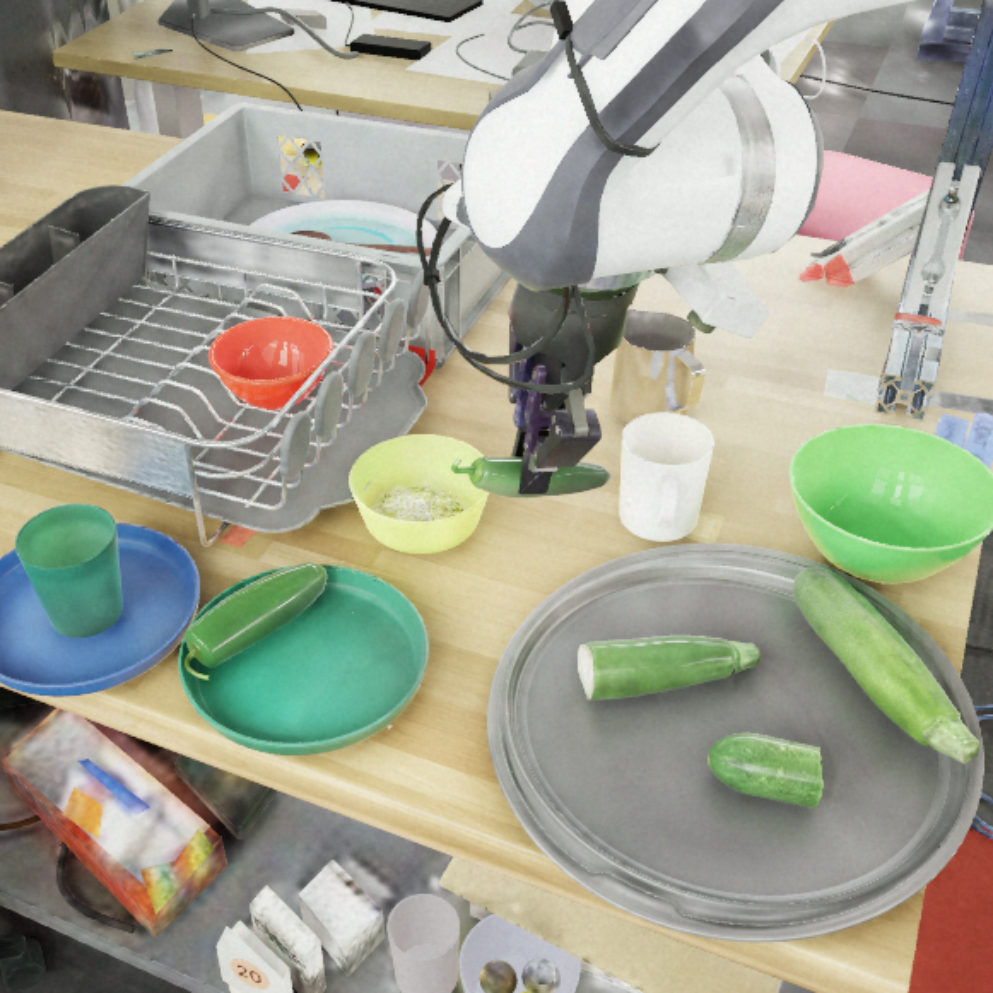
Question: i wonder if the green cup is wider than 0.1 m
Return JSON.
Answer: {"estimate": false}

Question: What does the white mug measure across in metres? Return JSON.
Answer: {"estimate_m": 0.067}

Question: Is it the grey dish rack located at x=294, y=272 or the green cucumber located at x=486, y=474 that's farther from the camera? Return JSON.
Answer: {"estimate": "grey dish rack"}

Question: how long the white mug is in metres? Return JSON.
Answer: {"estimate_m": 0.106}

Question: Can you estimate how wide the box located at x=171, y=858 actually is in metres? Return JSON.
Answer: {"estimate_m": 0.128}

